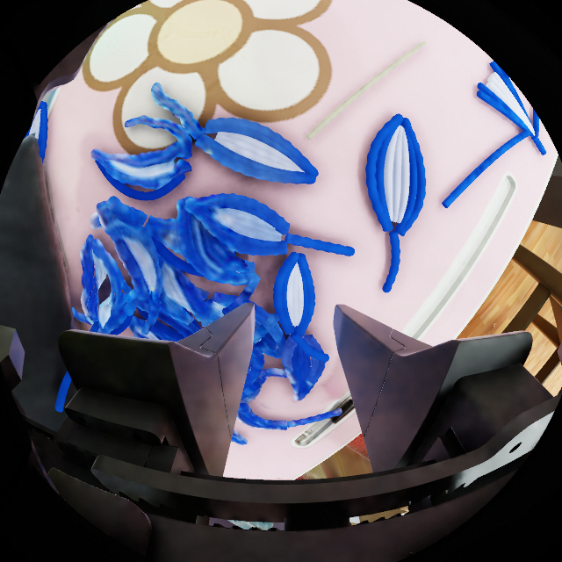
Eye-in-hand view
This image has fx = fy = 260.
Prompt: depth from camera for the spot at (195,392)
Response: 4.8 cm.

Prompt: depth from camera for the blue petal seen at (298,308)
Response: 15.1 cm.

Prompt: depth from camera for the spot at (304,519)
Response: 2.8 cm.

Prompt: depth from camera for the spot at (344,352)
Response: 9.5 cm.

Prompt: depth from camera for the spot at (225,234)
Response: 13.1 cm.

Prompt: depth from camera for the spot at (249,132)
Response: 12.3 cm.

